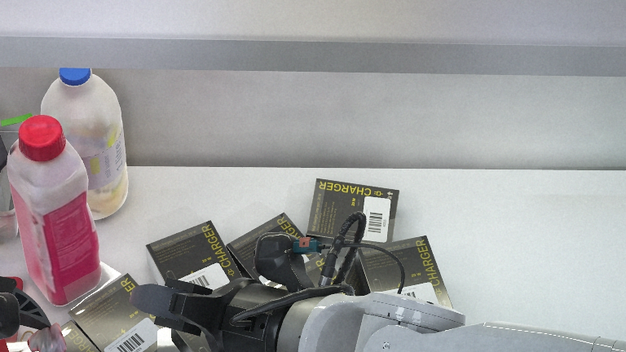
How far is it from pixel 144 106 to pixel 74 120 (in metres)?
0.115

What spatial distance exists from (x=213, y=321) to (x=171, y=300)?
0.041 m

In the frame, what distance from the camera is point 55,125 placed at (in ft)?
4.281

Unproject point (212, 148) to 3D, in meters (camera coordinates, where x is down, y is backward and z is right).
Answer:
(-0.030, -1.558, -0.109)

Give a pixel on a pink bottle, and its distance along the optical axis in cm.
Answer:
(59,246), 138.4 cm

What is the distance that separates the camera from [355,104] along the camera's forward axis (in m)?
1.504

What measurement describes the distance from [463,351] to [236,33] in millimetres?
281

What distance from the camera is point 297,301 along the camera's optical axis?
1.125 m

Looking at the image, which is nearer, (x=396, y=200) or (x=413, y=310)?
(x=413, y=310)

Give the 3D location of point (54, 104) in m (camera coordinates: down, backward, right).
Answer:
(-0.069, -1.402, -0.252)

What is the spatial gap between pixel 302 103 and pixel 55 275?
0.309 meters

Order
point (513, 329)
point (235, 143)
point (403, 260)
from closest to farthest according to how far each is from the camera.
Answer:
point (513, 329), point (403, 260), point (235, 143)

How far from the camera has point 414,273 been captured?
143.0cm

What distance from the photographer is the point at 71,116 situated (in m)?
1.397

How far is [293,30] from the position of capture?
1.051 m

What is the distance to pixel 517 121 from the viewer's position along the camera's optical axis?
1.535m

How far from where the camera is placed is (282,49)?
1.053m

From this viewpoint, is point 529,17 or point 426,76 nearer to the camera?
point 529,17
